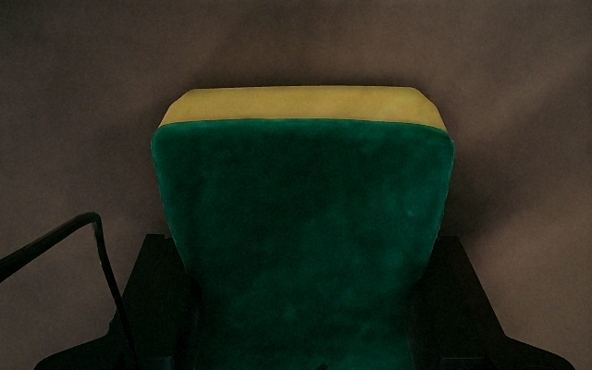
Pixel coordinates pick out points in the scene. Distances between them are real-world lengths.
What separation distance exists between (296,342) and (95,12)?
0.321 ft

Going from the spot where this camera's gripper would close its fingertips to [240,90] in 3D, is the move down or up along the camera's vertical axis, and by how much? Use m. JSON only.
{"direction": "up", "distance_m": 0.044}

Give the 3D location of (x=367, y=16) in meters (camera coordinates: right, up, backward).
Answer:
(0.017, 0.041, -0.138)

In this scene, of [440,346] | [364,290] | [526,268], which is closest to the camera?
[440,346]

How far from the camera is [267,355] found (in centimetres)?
15.2

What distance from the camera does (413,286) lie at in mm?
141

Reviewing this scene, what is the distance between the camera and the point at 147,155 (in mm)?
155

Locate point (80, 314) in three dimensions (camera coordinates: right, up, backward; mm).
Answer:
(-69, -42, -181)

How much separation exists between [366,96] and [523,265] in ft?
0.253

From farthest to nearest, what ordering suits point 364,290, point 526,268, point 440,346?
point 526,268
point 364,290
point 440,346

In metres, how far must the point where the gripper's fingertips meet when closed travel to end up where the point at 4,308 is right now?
0.097

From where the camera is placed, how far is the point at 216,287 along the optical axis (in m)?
0.143

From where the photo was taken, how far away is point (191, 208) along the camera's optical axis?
0.131 metres

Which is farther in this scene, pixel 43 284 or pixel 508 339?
pixel 43 284

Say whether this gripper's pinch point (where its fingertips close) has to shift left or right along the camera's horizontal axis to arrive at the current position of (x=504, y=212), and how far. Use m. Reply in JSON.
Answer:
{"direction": "right", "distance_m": 0.058}

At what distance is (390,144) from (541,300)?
0.302ft

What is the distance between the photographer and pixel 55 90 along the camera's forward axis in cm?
14.7

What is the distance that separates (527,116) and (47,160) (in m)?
0.130

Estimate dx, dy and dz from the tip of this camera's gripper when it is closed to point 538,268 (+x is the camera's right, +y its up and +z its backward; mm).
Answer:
(72, -5, -4)

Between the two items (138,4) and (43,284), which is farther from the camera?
(43,284)

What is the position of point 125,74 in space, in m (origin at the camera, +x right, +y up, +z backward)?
(-0.044, 0.028, -0.145)

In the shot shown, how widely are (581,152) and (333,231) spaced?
0.075 metres

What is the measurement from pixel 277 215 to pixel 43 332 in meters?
0.102

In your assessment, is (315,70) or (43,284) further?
(43,284)

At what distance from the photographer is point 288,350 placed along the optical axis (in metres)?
0.151

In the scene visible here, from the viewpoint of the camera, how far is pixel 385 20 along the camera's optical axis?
5.45 inches

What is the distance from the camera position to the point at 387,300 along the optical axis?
14.4 centimetres
